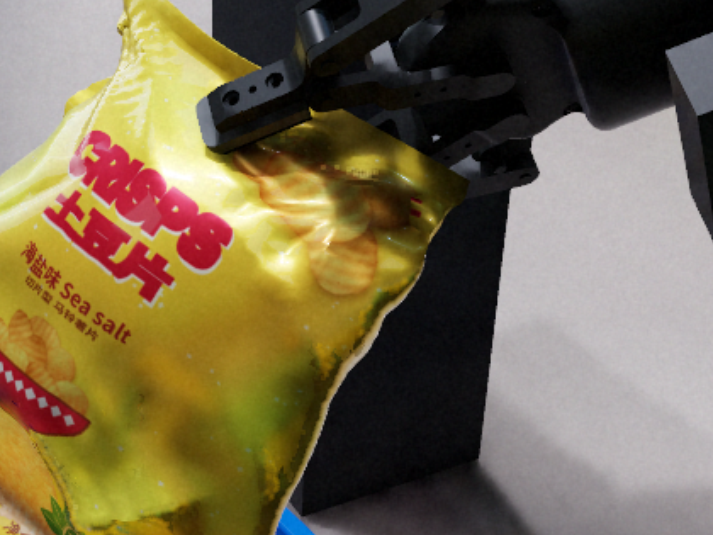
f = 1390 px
(1) Estimate the camera's range to pixel x=41, y=213. (Unit: centimetres) Answer in a sentence.
Solution: Relative to the camera, pixel x=41, y=213 sits at a depth of 48.5 cm.
(2) How far off is pixel x=533, y=196 from whoever took this picture in centimetres? Answer in a sentence.
Solution: The distance between the lens and pixel x=533, y=196 is 133.4 cm.
(3) Depth to pixel x=111, y=152, please. (Unit: centimetres) Answer in a sentence.
Solution: The estimated depth of pixel x=111, y=152 from the camera is 48.2 cm.
(4) From this vantage point, how far off is pixel x=659, y=374 in centimetres? Answer in a sentence.
Solution: In this image, the depth of pixel x=659, y=374 is roughly 108.3 cm.
